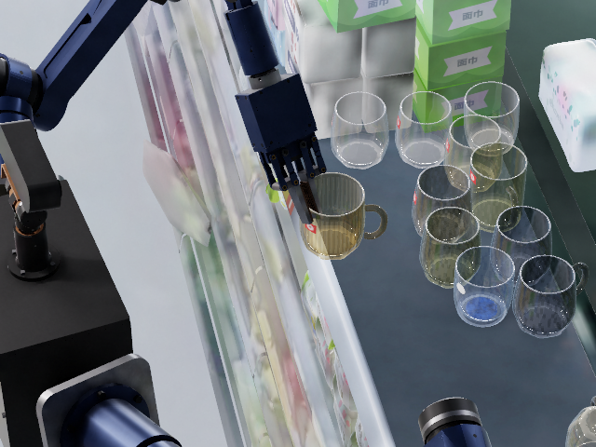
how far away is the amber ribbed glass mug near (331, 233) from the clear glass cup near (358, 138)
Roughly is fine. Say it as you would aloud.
twenty-eight centimetres

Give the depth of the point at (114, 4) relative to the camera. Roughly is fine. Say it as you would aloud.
three hundred eleven centimetres

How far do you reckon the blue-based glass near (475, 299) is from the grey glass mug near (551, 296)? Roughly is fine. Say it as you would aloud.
ten centimetres

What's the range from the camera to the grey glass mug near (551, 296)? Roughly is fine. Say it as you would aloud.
two hundred eighty-three centimetres

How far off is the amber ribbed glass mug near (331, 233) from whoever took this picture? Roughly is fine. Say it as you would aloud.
two hundred eighty-five centimetres

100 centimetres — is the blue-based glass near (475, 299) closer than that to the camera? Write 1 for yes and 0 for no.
0

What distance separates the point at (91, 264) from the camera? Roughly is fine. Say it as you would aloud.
two hundred eighty-six centimetres

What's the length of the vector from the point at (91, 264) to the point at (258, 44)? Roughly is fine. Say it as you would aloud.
thirty-eight centimetres

